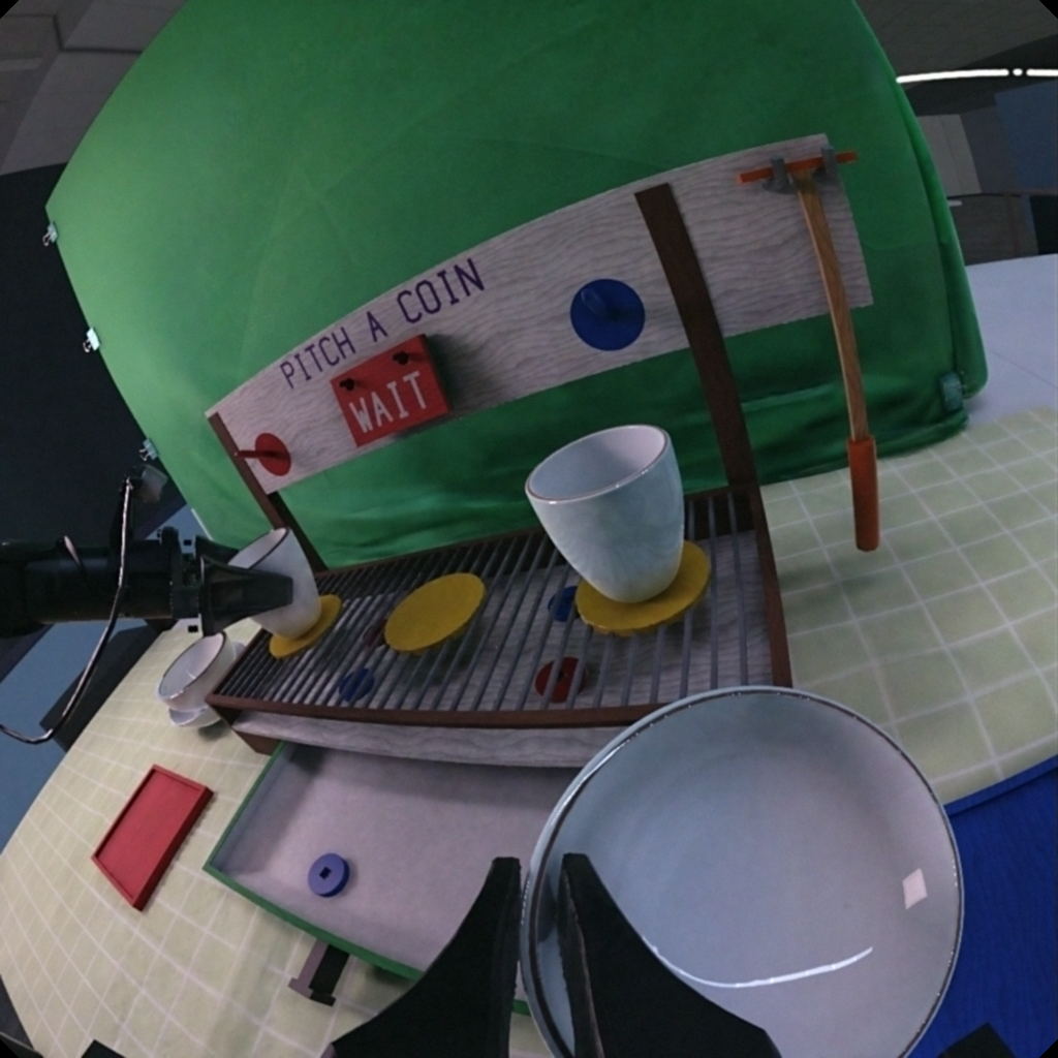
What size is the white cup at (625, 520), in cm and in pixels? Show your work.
Physical span ~ 9.1 cm
Edges: (584, 437), (661, 591)
Apparent span = sqrt((661 - 584)**2 + (591 - 437)**2) = 172 px
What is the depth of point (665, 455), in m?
0.21
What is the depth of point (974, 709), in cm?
17.4
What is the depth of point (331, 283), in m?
0.43
